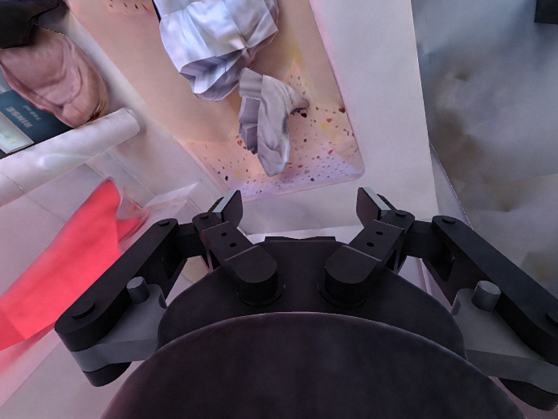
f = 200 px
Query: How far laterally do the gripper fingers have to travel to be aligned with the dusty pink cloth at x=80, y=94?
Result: 331mm left
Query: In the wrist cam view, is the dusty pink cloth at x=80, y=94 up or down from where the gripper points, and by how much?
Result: 84mm up
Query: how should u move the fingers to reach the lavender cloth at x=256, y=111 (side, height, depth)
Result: 70mm left, 60mm up and 220mm forward
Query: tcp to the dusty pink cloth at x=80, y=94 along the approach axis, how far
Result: 177mm
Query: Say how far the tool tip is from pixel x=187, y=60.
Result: 263mm
